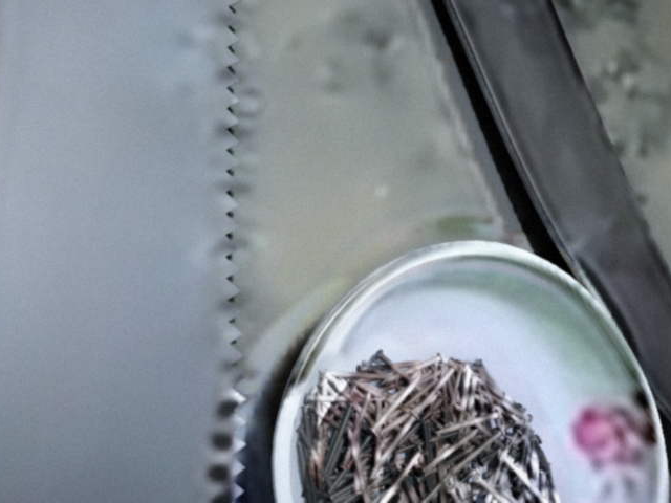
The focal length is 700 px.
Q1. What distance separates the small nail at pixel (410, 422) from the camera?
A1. Maybe 17 cm.

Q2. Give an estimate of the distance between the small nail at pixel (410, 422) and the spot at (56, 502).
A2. That's roughly 8 cm.

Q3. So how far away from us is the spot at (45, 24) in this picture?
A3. About 16 cm.

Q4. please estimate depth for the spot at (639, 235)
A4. Roughly 20 cm from the viewpoint.

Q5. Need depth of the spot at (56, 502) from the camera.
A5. I'd estimate 14 cm.

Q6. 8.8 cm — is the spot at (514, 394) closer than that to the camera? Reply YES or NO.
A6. NO

